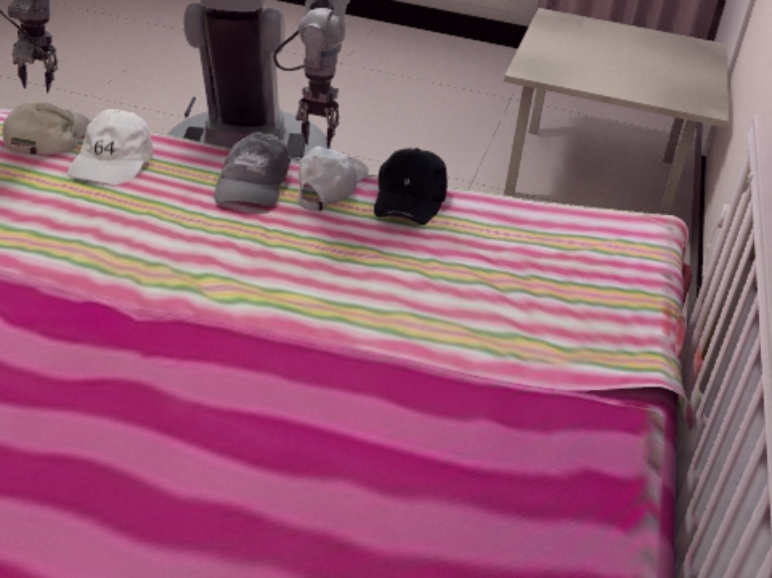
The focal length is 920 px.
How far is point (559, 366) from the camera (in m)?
1.780
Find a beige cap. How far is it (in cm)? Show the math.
Location: (61, 130)
Edge pixels: (45, 102), (45, 153)
Span in the image = 153 - 102 = 51 px
Actual span ≈ 13.3 cm
Distance = focal length * actual span / span in the image = 920 * 13.3 / 51 = 239.9 cm
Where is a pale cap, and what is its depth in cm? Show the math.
Location: (341, 179)
Edge pixels: (297, 174), (356, 187)
Span in the image = sqrt((356 - 297)^2 + (187 - 174)^2) = 60 px
Actual span ≈ 15.3 cm
Distance = focal length * actual span / span in the image = 920 * 15.3 / 60 = 234.6 cm
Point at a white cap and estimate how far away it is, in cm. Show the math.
Location: (119, 161)
Edge pixels: (85, 137), (143, 163)
Span in the image = sqrt((143 - 85)^2 + (163 - 137)^2) = 64 px
Actual span ≈ 16.3 cm
Distance = focal length * actual span / span in the image = 920 * 16.3 / 64 = 234.3 cm
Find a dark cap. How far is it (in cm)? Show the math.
Location: (422, 182)
Edge pixels: (379, 179), (447, 191)
Span in the image = sqrt((447 - 379)^2 + (191 - 179)^2) = 69 px
Actual span ≈ 17.7 cm
Distance = focal length * actual span / span in the image = 920 * 17.7 / 69 = 236.0 cm
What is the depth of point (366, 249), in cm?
209.9
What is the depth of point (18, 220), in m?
2.079
